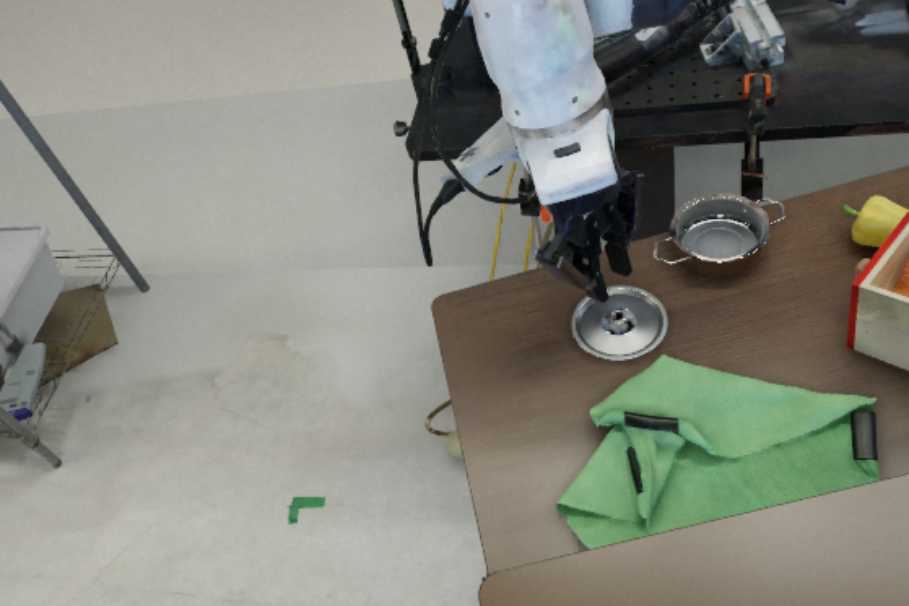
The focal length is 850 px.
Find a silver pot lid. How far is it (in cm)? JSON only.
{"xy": [595, 332], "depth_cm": 89.3}
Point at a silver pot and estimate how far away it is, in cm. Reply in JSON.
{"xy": [737, 220], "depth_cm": 93.9}
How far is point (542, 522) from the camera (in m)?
0.78
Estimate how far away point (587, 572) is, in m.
0.61
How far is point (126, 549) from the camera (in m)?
1.73
